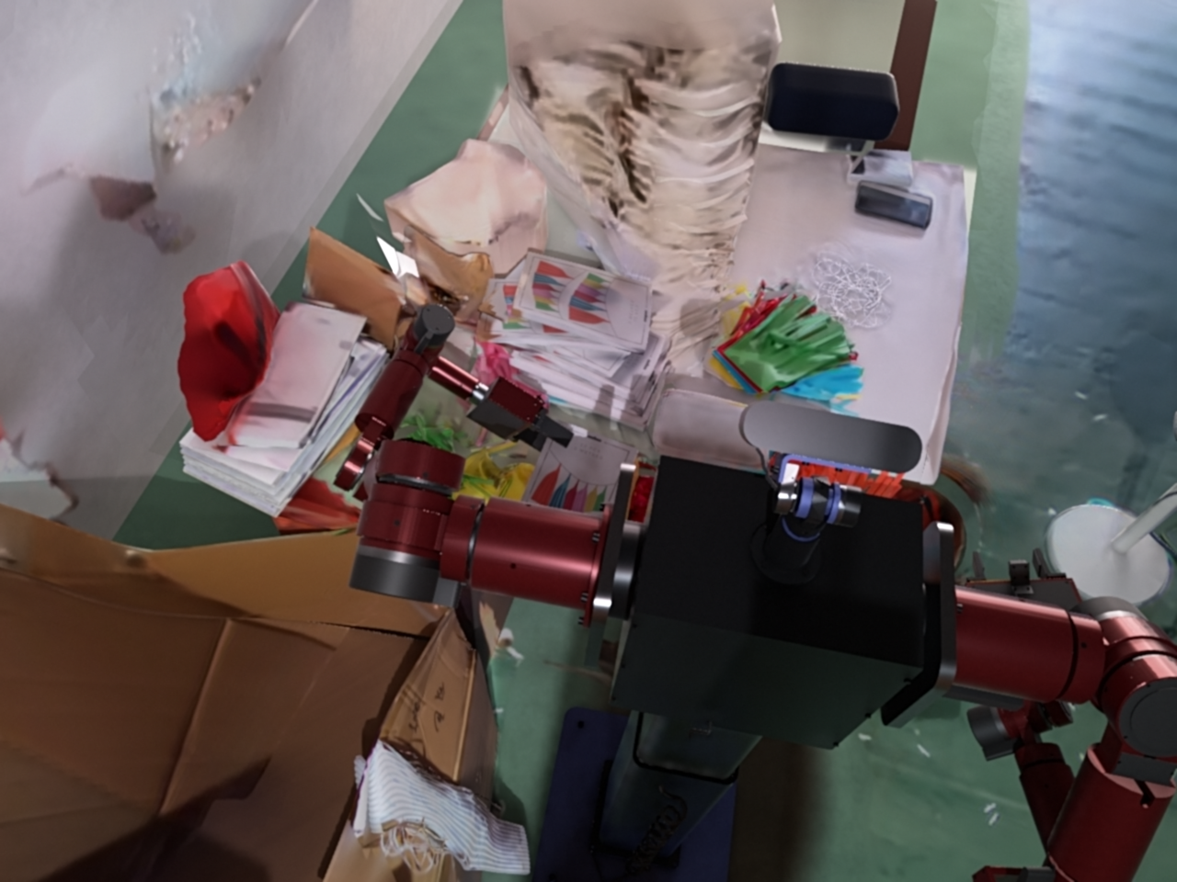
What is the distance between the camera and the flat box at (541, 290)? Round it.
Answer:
About 1.7 metres from the camera.
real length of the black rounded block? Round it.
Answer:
Estimated 0.3 metres.
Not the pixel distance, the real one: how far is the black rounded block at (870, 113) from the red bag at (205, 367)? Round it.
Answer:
Approximately 1.5 metres.
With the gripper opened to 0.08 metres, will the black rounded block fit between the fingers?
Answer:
no
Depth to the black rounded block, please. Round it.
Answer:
2.1 metres, roughly.
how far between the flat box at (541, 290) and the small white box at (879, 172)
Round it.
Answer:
Roughly 0.9 metres in a straight line.
